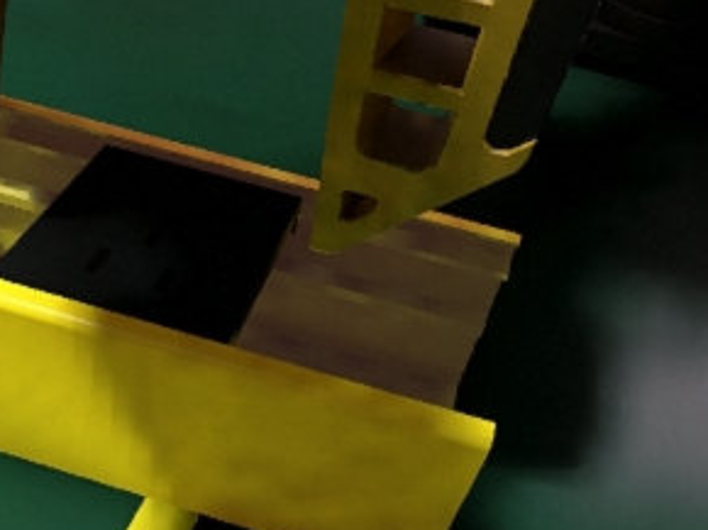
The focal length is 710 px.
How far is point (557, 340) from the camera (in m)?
0.20
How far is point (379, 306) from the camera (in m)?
0.16
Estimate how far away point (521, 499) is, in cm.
16.0
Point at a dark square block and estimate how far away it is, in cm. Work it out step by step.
Pixel: (196, 233)
Opposite edges: (46, 208), (270, 272)
Size in the image = sqrt((270 - 46)^2 + (272 - 208)^2) = 233 px
Physical size: about 4.4 cm
Depth = focal length * physical size / size in the image = 710 * 4.4 / 233 = 13.4 cm
